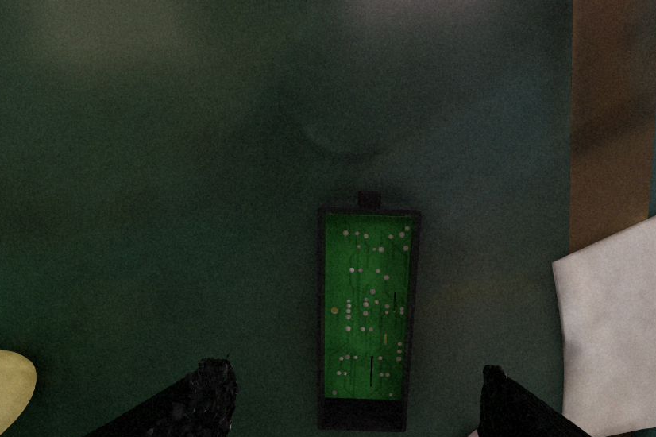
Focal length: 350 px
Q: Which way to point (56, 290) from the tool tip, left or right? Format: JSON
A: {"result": "left"}
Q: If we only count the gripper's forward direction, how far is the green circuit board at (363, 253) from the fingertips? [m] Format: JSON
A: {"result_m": 0.06}
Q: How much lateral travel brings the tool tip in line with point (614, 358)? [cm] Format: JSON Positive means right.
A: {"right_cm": 14}
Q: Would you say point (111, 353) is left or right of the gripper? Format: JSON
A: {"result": "left"}
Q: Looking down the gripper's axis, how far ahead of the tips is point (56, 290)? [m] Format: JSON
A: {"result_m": 0.09}
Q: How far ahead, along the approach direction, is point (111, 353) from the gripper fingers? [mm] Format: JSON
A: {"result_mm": 83}
